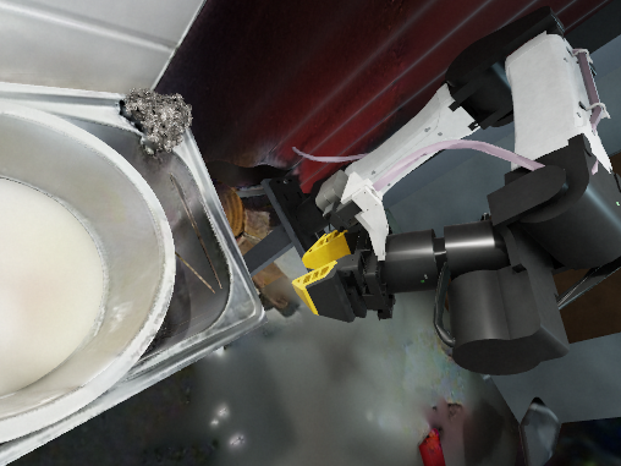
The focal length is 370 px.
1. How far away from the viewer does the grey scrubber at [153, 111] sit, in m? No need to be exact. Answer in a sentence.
The grey scrubber at [153, 111] lies at roughly 0.5 m from the camera.
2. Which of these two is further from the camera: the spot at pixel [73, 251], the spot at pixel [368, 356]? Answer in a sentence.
Between the spot at pixel [368, 356] and the spot at pixel [73, 251], the one that lies farther from the camera is the spot at pixel [368, 356].
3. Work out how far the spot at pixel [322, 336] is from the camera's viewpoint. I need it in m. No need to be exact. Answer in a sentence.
The depth at the spot at pixel [322, 336] is 1.7 m.
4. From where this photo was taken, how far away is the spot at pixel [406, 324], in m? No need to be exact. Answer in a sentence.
The camera sees the spot at pixel [406, 324] at a depth of 2.1 m.
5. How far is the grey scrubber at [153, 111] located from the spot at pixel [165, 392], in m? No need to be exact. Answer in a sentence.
The distance from the grey scrubber at [153, 111] to the spot at pixel [165, 392] is 0.9 m.
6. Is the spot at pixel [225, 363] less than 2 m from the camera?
Yes
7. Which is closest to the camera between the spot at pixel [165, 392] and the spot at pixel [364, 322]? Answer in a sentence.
In this photo, of the spot at pixel [165, 392] and the spot at pixel [364, 322], the one closer to the camera is the spot at pixel [165, 392].
